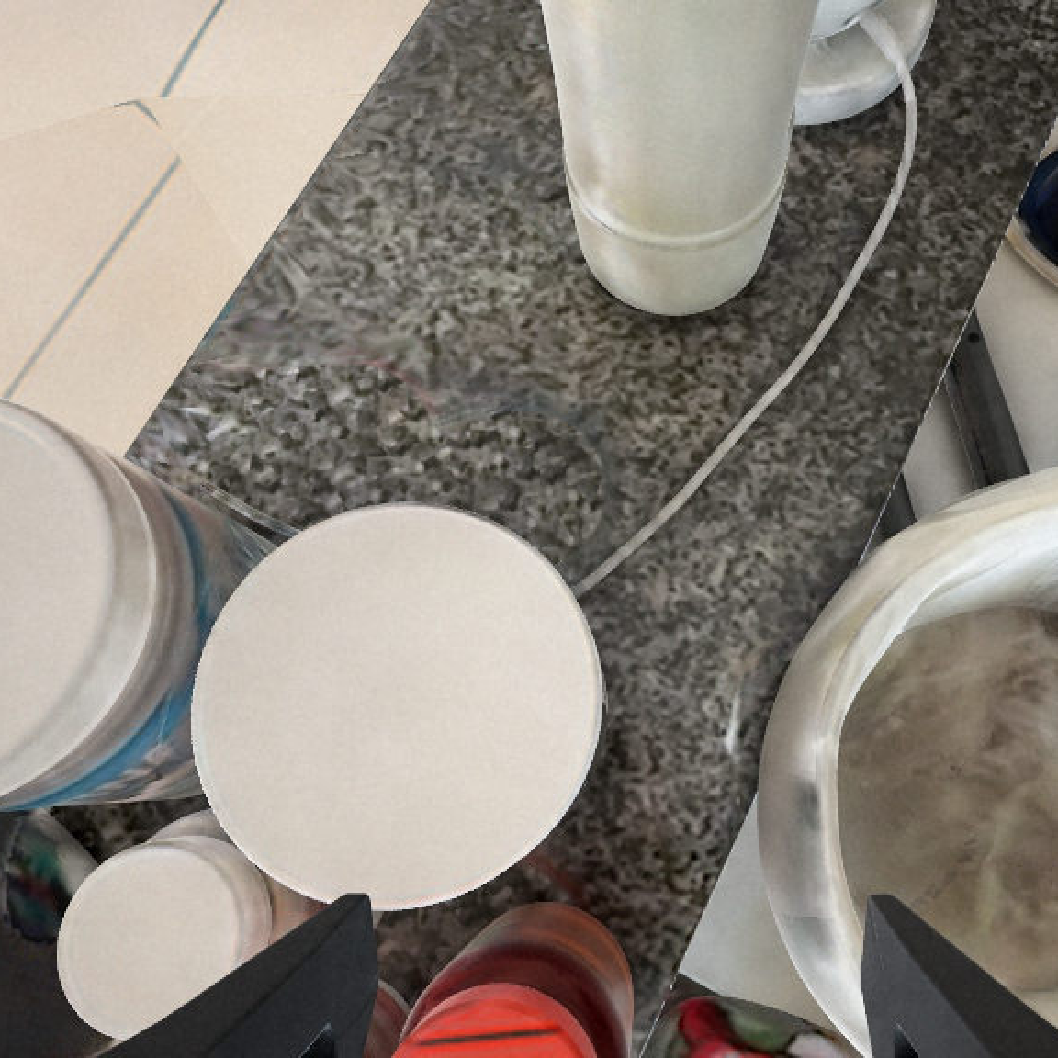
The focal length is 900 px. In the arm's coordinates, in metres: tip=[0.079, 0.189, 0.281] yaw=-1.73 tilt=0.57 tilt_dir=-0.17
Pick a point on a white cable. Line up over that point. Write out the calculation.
White cable: pixel (893, 50)
Going straight down, the gripper lands at: (638, 824)
Error right in the picture ≈ 0.092 m
Error up in the picture ≈ 0.269 m
Picture right, in the arm's axes = (cos(yaw), sin(yaw)) = (cos(-1.73), sin(-1.73)) = (-0.159, -0.987)
Picture up, in the arm's axes = (-sin(yaw), cos(yaw)) = (0.987, -0.159)
Move = error right · picture right + error up · picture up = 0.092 · (-0.159, -0.987) + 0.269 · (0.987, -0.159) = (0.251, -0.134) m
Target = tip + move = (0.079, 0.189) + (0.251, -0.134) = (0.330, 0.055) m
Length of the move = √(0.251² + (-0.134)²) = 0.285 m
Lined up before moving (within 0.02 m)? 0.285 ≥ 0.02, so no
